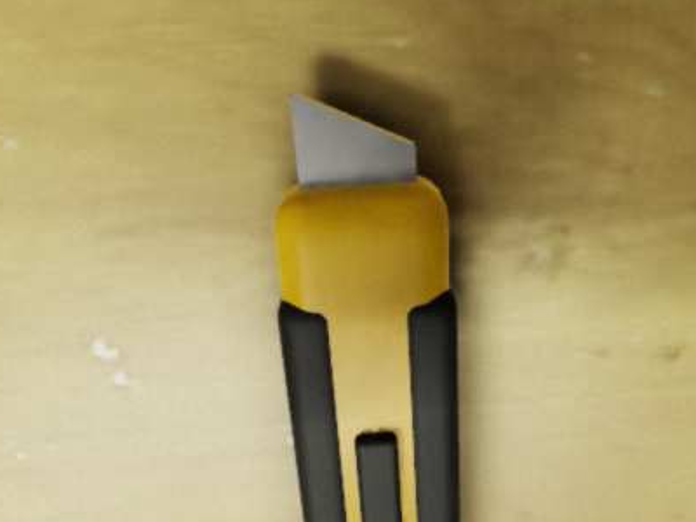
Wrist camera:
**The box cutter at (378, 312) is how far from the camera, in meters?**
Approximately 0.115 m.

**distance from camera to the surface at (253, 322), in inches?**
Approximately 5.3 in.

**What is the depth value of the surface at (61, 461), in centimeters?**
Approximately 14.7 cm.

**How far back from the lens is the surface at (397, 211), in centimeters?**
Approximately 11.0 cm.

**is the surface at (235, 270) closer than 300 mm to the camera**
Yes.

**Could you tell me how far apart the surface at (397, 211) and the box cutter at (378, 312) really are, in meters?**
Approximately 0.018 m.

